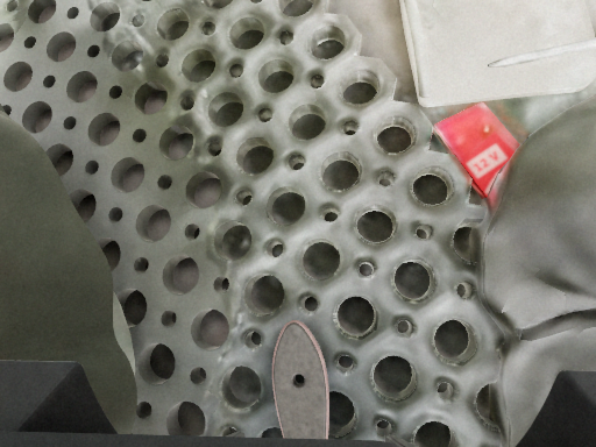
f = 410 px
[request] Measure the grey perforated mat at (135, 134) to the flat paintbrush at (303, 399), straight line.
A: 30.1 cm B: 12.8 cm C: 19.6 cm
[reply] C
[request] Tell me the distance between the camera and the flat paintbrush at (303, 399).
A: 10.5 cm B: 21.6 cm
[reply] B
[request] Which one is deeper in the image, pixel (277, 411) or the grey perforated mat at (135, 134)?
A: the grey perforated mat at (135, 134) B: pixel (277, 411)
[reply] A
[request] Give me the range from the camera to pixel (100, 271).
A: 7.8 cm B: 15.8 cm C: 3.9 cm
[reply] B
[request] Measured from the camera, is pixel (292, 73) farther than pixel (527, 236)?
A: No B: Yes
[reply] B
[request] Which one is closer up, pixel (92, 79) or pixel (342, 68)?
A: pixel (342, 68) B: pixel (92, 79)
[reply] A
